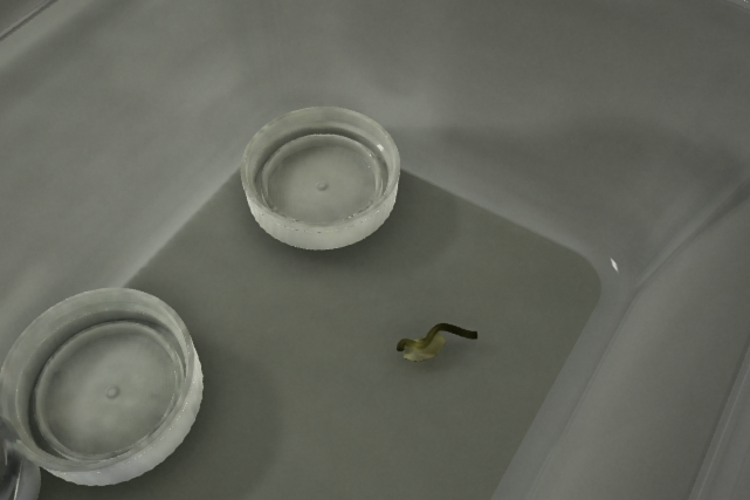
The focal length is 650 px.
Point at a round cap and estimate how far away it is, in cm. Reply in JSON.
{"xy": [98, 389], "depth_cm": 11.4}
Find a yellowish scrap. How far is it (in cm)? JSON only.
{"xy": [424, 351], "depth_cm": 11.6}
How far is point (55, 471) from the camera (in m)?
0.10
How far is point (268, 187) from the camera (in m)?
0.14
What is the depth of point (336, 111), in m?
0.14
